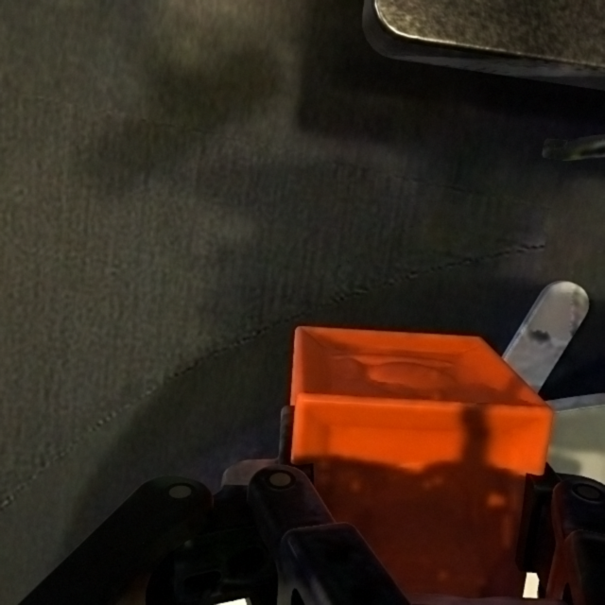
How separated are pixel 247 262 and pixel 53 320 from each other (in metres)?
0.334

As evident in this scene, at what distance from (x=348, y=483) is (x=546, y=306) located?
0.962m

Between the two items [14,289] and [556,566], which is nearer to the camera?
[556,566]

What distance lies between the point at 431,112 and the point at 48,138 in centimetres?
59.7

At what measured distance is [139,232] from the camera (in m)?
1.024

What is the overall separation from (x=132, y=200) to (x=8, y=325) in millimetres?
295

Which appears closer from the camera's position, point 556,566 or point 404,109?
point 556,566

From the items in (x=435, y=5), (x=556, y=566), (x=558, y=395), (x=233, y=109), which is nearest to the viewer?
(x=556, y=566)

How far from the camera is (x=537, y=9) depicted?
0.241m

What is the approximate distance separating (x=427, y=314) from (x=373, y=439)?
0.932m

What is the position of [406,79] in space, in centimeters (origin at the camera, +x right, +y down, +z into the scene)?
(16.1, -34.2, 98.3)

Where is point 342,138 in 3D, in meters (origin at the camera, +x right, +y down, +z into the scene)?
(0.063, -0.256, 0.998)

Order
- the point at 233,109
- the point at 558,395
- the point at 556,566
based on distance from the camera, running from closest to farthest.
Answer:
1. the point at 556,566
2. the point at 233,109
3. the point at 558,395

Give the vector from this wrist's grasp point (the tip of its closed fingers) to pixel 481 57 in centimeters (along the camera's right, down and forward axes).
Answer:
(4.7, -13.3, 7.9)

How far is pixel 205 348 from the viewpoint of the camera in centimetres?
105.8

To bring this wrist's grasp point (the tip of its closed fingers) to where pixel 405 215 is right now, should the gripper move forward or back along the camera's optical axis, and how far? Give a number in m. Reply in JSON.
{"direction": "forward", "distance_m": 0.848}

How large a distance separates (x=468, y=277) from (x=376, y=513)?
93.7 cm

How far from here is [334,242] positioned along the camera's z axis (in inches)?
40.45

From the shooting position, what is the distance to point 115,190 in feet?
3.321

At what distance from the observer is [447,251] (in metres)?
1.030

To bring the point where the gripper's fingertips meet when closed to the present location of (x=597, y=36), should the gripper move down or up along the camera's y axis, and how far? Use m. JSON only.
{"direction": "up", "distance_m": 0.138}

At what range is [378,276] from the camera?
1.037 m

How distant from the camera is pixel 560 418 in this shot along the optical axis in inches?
11.92

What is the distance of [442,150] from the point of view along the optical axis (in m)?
1.002

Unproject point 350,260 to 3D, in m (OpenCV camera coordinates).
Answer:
(0.077, -0.068, 1.033)

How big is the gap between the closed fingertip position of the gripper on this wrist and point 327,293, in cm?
87.2

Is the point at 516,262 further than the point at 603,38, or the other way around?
the point at 516,262
